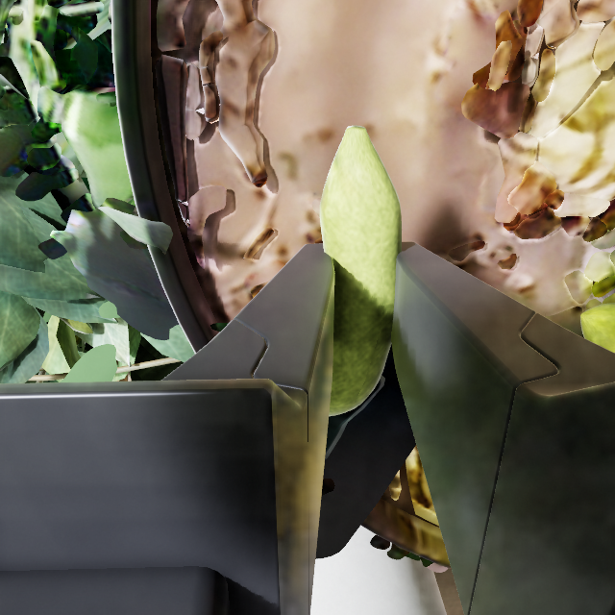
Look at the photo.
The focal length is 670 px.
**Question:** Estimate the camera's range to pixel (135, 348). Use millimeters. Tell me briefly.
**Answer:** The scene depth at pixel (135, 348) is 344 millimetres.

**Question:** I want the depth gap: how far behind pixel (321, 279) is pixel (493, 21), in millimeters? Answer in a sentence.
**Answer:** The front-to-back separation from pixel (321, 279) back to pixel (493, 21) is 24 millimetres.

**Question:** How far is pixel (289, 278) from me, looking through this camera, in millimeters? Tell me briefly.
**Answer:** The scene depth at pixel (289, 278) is 91 millimetres.

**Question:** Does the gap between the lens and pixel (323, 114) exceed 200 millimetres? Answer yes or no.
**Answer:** No.

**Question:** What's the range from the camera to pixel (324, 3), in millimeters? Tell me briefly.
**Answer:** The range from the camera to pixel (324, 3) is 113 millimetres.

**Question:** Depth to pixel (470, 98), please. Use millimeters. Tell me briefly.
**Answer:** From the lens, pixel (470, 98) is about 112 millimetres away.

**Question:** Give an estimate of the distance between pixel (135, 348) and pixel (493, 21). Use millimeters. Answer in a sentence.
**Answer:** The segment joining pixel (135, 348) and pixel (493, 21) has a length of 269 millimetres.

